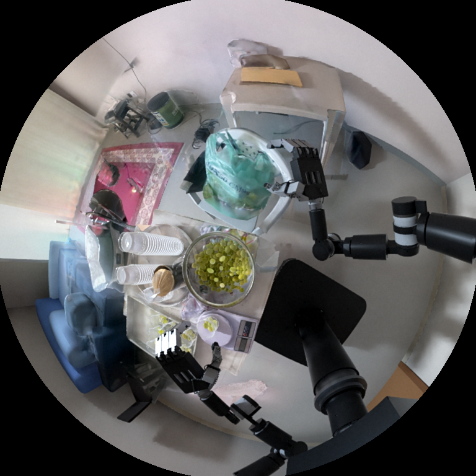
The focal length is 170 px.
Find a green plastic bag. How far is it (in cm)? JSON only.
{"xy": [230, 177], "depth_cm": 66.4}
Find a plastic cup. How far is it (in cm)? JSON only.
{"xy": [121, 275], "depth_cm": 44.1}
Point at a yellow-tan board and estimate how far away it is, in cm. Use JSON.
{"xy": [251, 78], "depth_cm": 66.6}
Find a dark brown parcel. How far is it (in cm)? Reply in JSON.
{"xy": [255, 62], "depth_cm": 63.9}
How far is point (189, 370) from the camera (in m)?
0.335
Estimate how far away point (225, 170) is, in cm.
66.2
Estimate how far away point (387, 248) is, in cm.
30.4
